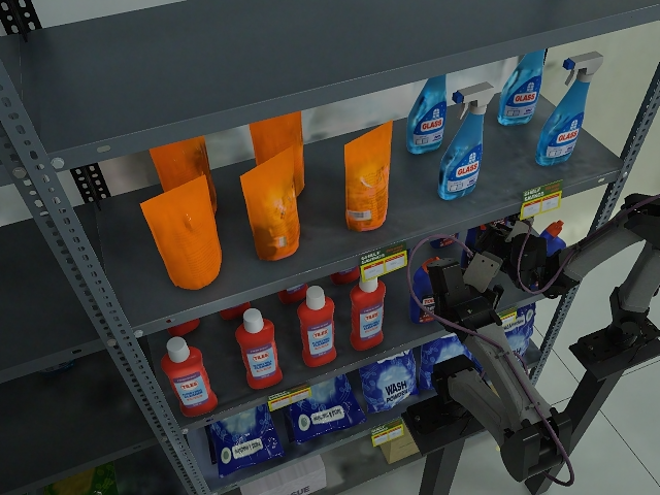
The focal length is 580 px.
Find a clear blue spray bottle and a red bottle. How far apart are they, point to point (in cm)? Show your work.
Clear blue spray bottle: at (515, 99), depth ≈ 134.1 cm
Red bottle: at (256, 343), depth ≈ 122.7 cm
Offset across the image ≈ 80.5 cm
Depth offset = 134.1 − 122.7 = 11.4 cm
Straight-line distance = √(offset across the image² + depth offset²) = √(80.5² + 11.4²) = 81.3 cm
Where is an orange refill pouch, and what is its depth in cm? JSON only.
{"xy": [371, 189], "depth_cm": 109.5}
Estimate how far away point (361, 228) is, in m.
1.159
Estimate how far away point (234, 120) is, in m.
0.814
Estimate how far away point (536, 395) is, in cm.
94.9
